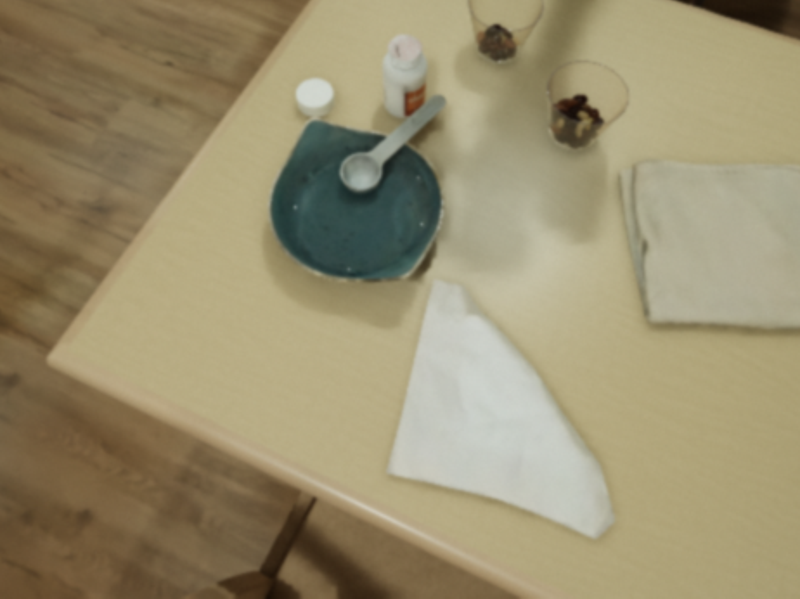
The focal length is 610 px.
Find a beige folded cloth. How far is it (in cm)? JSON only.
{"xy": [722, 248], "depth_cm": 64.4}
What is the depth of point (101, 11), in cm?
181.6
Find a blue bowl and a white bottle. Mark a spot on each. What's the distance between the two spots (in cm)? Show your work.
Blue bowl: at (357, 232), depth: about 64.4 cm
White bottle: at (400, 70), depth: about 66.0 cm
Gap in the image plane: about 18.4 cm
Depth gap = 66.0 - 64.4 = 1.6 cm
Total distance = sqrt(gap in the image plane^2 + depth gap^2) = sqrt(18.4^2 + 1.6^2) = 18.5 cm
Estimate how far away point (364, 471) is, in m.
0.557
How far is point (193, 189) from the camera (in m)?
0.676
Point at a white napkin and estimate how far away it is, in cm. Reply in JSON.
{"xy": [456, 392], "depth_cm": 58.3}
